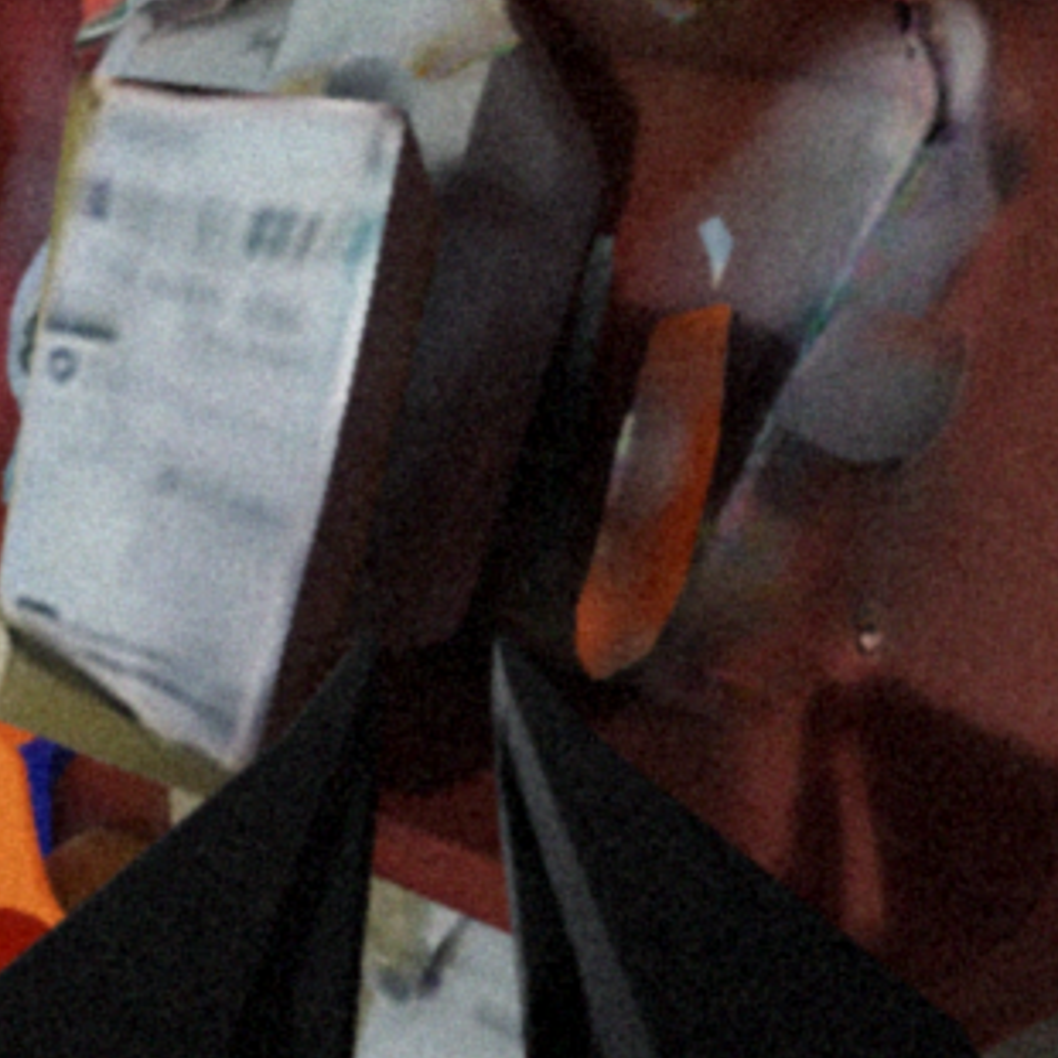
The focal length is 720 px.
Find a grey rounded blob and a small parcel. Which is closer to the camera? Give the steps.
Grey rounded blob: pixel (916, 366), depth ≈ 20.2 cm
Small parcel: pixel (151, 438), depth ≈ 14.8 cm
Depths: 14.8 < 20.2
Closer to the camera: small parcel
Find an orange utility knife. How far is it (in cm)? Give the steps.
Position in the image: (656, 435)
Edge pixels: (611, 675), (702, 307)
Span in pixels = √((702 - 611)² + (675 - 307)²) = 379 px
True span ≈ 12.8 cm
Depth = focal length × true span / span in pixels = 720 × 12.8 / 379 = 24.3 cm
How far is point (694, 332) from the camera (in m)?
0.235
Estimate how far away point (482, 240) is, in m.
0.204
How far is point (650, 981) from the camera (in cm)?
4.6
